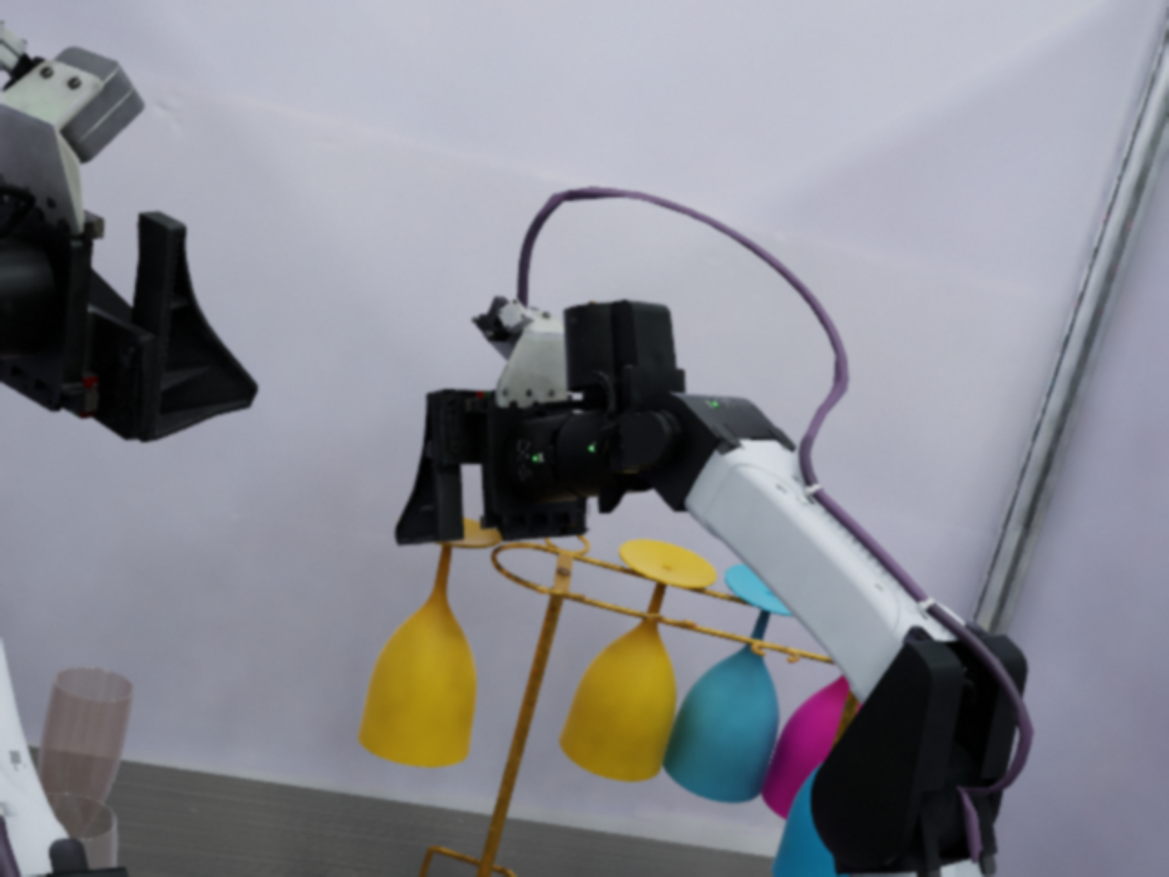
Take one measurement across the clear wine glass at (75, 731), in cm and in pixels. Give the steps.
Physical size ~ 5.4 cm
Opposite edges: (43, 725), (124, 741)
Size in pixels = sqrt((124 - 43)**2 + (741 - 725)**2) = 83 px
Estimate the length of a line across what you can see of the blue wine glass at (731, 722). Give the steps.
Physical size ~ 7.8 cm
Opposite edges: (679, 707), (777, 735)
Size in pixels = sqrt((777 - 679)**2 + (735 - 707)**2) = 102 px
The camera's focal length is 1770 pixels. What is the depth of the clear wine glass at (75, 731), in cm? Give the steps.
Distance = focal length * physical size / size in pixels = 1770 * 5.4 / 83 = 115.2 cm
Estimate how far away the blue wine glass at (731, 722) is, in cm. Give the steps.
Distance = focal length * physical size / size in pixels = 1770 * 7.8 / 102 = 135.4 cm
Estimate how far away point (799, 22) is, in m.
1.51
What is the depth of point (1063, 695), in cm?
156.4
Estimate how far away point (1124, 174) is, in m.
1.58
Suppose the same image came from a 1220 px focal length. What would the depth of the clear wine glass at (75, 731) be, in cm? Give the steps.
Distance = focal length * physical size / size in pixels = 1220 * 5.4 / 83 = 79.4 cm
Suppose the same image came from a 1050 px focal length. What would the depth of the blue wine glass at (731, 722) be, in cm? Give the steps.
Distance = focal length * physical size / size in pixels = 1050 * 7.8 / 102 = 80.3 cm
